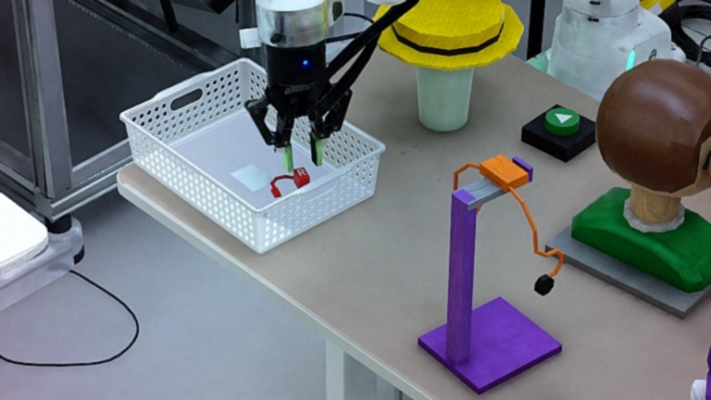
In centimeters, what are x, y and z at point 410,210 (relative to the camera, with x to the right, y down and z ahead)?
(7.0, 1.4, 241.5)

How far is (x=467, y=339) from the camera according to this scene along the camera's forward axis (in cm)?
214.2

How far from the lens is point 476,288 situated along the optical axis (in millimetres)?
2288

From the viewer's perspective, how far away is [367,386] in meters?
2.82

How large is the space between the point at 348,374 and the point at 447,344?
63.2 centimetres

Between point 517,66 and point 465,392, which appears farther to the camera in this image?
point 517,66

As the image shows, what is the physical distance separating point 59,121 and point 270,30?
1358 mm

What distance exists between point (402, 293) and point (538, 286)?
0.839 feet

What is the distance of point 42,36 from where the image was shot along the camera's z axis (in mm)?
3466

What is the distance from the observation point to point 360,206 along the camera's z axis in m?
2.42

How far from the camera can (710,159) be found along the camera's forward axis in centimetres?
217.9

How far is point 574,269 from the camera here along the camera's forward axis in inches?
91.24

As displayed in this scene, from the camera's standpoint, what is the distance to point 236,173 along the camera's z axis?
2.48 metres

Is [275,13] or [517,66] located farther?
[517,66]

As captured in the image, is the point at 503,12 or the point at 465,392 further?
the point at 503,12

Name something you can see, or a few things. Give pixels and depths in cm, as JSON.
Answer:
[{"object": "red earbud", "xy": [302, 177], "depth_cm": 243.1}, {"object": "purple stand", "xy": [478, 353], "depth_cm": 217.4}, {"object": "neckband", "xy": [502, 174], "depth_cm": 204.2}, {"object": "white basket", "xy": [229, 171], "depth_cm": 247.9}, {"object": "black box", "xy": [564, 124], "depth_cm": 250.3}]

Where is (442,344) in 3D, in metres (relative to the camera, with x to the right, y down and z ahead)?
(0.099, 0.166, 2.186)

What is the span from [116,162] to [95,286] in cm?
25.2
